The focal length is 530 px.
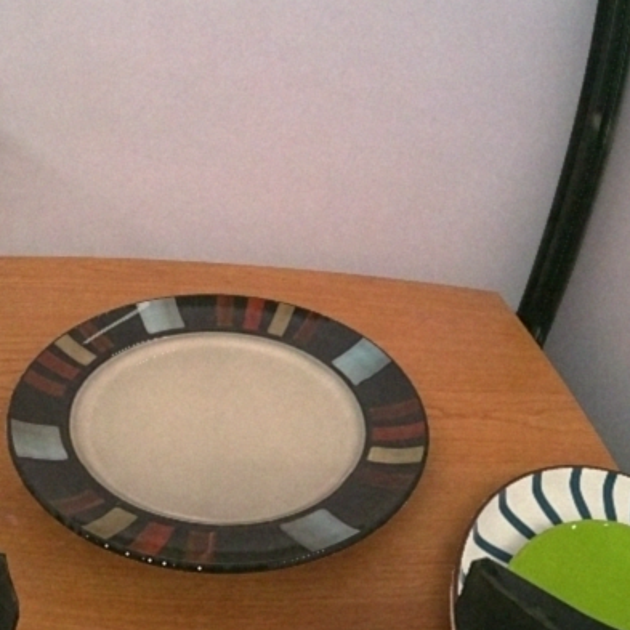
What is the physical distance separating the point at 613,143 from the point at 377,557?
0.41 metres

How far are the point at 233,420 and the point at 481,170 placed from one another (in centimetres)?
32.4

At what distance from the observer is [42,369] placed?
26.9 cm

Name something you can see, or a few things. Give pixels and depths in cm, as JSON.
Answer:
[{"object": "beige plate", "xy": [106, 441], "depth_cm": 25.2}]

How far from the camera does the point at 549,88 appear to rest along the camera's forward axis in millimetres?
422

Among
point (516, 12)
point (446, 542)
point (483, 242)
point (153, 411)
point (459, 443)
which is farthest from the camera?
point (483, 242)

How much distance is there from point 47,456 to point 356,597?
156 mm

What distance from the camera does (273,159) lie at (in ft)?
1.45

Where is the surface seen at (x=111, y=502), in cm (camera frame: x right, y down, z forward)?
(-8.7, 8.0, 20.6)

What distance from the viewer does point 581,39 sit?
399 millimetres

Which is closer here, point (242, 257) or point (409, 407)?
point (409, 407)

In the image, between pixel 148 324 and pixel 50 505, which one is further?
pixel 148 324

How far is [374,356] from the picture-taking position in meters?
0.33

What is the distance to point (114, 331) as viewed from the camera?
1.051ft

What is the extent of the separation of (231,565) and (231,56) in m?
0.37

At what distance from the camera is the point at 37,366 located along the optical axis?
26.9 centimetres

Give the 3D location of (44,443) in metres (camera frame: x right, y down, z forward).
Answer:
(-0.129, 0.060, 0.226)

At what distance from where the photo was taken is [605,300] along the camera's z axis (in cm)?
42.9
